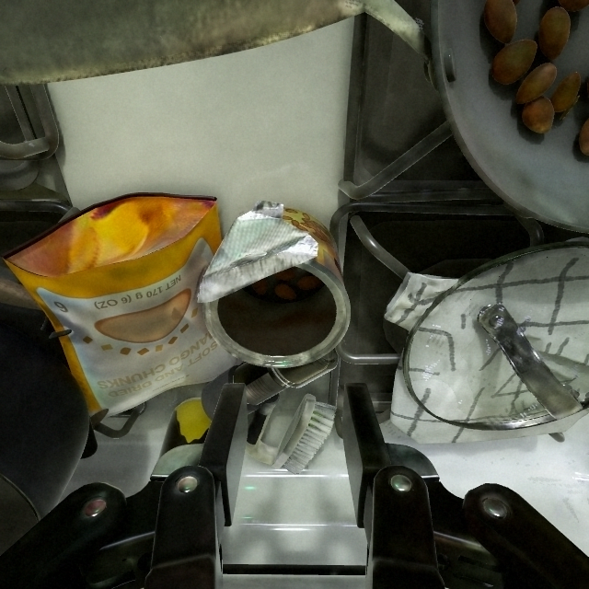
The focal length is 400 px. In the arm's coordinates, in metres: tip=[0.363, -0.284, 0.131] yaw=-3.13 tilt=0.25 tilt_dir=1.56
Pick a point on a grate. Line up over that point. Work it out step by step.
Grate: pixel (399, 208)
Where the gripper would land: (295, 264)
Gap right in the image ≈ 0.068 m
Gap up in the image ≈ 0.005 m
Image right, in the arm's axes = (cos(yaw), sin(yaw)) = (cos(-3.13), sin(-3.13)) = (-1.000, -0.012)
Image up, in the arm's axes = (-sin(yaw), cos(yaw)) = (0.012, -1.000)
Move = gap right × image right + gap up × image up = 0.068 × (-1.000, -0.012) + 0.005 × (0.012, -1.000) = (-0.068, -0.006) m
New position = tip + move = (0.363, -0.284) + (-0.068, -0.006) = (0.295, -0.290) m
Length of the move = √((-0.068)² + (-0.006)²) = 0.068 m
Lined up to begin with (within 0.02 m)? 0.068 ≥ 0.02, so no
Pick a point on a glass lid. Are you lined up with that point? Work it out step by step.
Glass lid: pixel (516, 344)
Where the gripper would land: (295, 264)
Gap right in the image ≈ 0.132 m
Gap up in the image ≈ -0.053 m
Image right, in the arm's axes = (cos(yaw), sin(yaw)) = (cos(-3.13), sin(-3.13)) = (-1.000, -0.012)
Image up, in the arm's axes = (-sin(yaw), cos(yaw)) = (0.012, -1.000)
Move = gap right × image right + gap up × image up = 0.132 × (-1.000, -0.012) + (-0.053) × (0.012, -1.000) = (-0.133, 0.051) m
New position = tip + move = (0.363, -0.284) + (-0.133, 0.051) = (0.230, -0.233) m
Length of the move = √((-0.133)² + 0.051²) = 0.142 m
Lined up (within 0.02 m)? 0.142 ≥ 0.02, so no
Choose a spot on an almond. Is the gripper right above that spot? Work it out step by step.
Almond: pixel (493, 18)
Where the gripper would land: (295, 264)
Gap right in the image ≈ 0.080 m
Gap up in the image ≈ 0.107 m
Image right, in the arm's axes = (cos(yaw), sin(yaw)) = (cos(-3.13), sin(-3.13)) = (-1.000, -0.012)
Image up, in the arm's axes = (-sin(yaw), cos(yaw)) = (0.012, -1.000)
Move = gap right × image right + gap up × image up = 0.080 × (-1.000, -0.012) + 0.107 × (0.012, -1.000) = (-0.079, -0.108) m
New position = tip + move = (0.363, -0.284) + (-0.079, -0.108) = (0.284, -0.392) m
Length of the move = √((-0.079)² + (-0.108)²) = 0.134 m
Lined up (within 0.02 m)? 0.134 ≥ 0.02, so no
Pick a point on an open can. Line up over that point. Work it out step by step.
Open can: pixel (282, 333)
Where the gripper would land: (295, 264)
Gap right in the image ≈ -0.009 m
Gap up in the image ≈ -0.074 m
Image right, in the arm's axes = (cos(yaw), sin(yaw)) = (cos(-3.13), sin(-3.13)) = (-1.000, -0.012)
Image up, in the arm's axes = (-sin(yaw), cos(yaw)) = (0.012, -1.000)
Move = gap right × image right + gap up × image up = -0.009 × (-1.000, -0.012) + (-0.074) × (0.012, -1.000) = (0.008, 0.074) m
New position = tip + move = (0.363, -0.284) + (0.008, 0.074) = (0.371, -0.210) m
Length of the move = √(0.008² + 0.074²) = 0.074 m
Lined up to begin with (within 0.02 m)? 0.074 ≥ 0.02, so no
